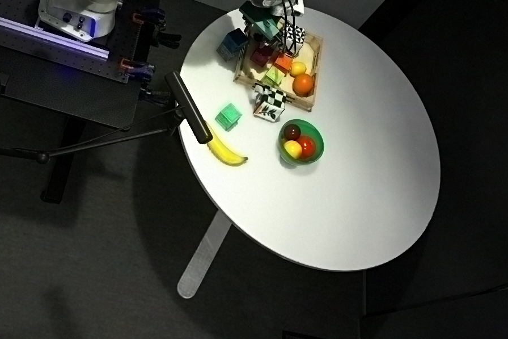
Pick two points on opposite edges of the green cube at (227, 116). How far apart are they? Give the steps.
True size ≈ 7.5 cm
Edge pixels: (220, 125), (236, 108)
Size in pixels = √((236 − 220)² + (125 − 108)²) = 23 px
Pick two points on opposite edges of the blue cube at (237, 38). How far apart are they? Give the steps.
True size ≈ 7.4 cm
Edge pixels: (226, 47), (244, 33)
Size in pixels = √((244 − 226)² + (47 − 33)²) = 23 px
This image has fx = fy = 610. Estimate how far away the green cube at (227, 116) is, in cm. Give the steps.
Distance = focal length × true size ÷ size in pixels = 610 × 7.5 ÷ 23 = 198.9 cm
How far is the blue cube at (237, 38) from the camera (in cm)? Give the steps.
Distance = focal length × true size ÷ size in pixels = 610 × 7.4 ÷ 23 = 196.3 cm
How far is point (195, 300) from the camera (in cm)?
238.1
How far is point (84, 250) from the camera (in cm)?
233.0
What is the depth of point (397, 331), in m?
2.308
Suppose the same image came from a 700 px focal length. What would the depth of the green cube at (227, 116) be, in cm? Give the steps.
Distance = focal length × true size ÷ size in pixels = 700 × 7.5 ÷ 23 = 228.3 cm
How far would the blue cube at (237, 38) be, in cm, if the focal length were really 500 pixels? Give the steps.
Distance = focal length × true size ÷ size in pixels = 500 × 7.4 ÷ 23 = 160.9 cm
